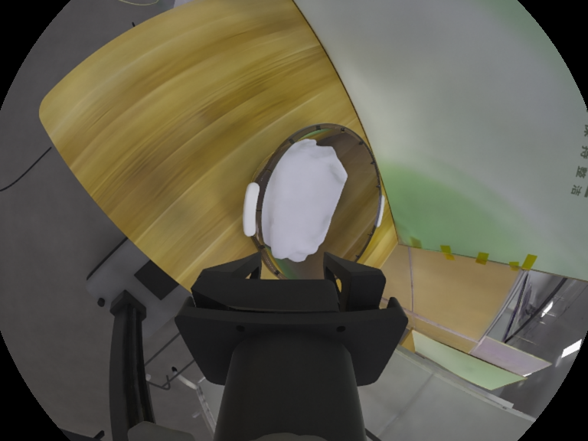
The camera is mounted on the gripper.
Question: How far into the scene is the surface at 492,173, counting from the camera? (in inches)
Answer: 17.9 in.

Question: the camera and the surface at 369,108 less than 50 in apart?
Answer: Yes.

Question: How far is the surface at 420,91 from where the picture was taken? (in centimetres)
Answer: 45.2 cm.

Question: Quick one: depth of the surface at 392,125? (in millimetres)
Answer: 598 mm.

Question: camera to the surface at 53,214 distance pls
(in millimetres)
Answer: 620 mm.

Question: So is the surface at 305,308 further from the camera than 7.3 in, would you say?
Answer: No.

